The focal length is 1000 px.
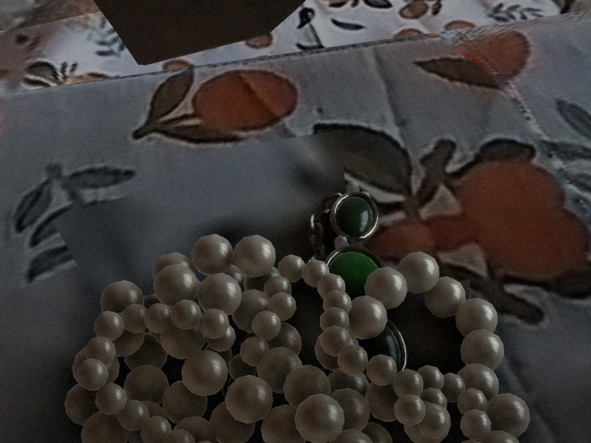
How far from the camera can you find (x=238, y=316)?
166 mm

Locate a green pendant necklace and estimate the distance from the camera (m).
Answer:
(354, 205), 0.188 m

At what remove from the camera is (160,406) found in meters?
0.160

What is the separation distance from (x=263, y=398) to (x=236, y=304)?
19 millimetres

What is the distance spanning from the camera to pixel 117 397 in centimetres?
15.2

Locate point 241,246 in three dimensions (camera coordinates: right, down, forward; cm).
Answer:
(-0.9, 0.4, 16.9)

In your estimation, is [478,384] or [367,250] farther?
[367,250]

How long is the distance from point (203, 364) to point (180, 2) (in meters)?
0.056

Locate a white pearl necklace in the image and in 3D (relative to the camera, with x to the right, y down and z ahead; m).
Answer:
[413, 381], at (0.018, 0.024, 0.150)

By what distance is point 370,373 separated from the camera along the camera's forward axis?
15.0 cm

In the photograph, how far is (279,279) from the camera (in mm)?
169

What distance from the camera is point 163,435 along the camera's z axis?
0.498 feet

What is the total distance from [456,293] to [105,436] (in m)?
0.064

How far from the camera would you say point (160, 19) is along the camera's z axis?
0.453 ft

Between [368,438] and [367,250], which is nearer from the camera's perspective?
[368,438]

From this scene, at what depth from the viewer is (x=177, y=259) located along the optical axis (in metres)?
0.170

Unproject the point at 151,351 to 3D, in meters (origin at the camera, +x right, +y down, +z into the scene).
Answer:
(-0.024, 0.022, 0.168)
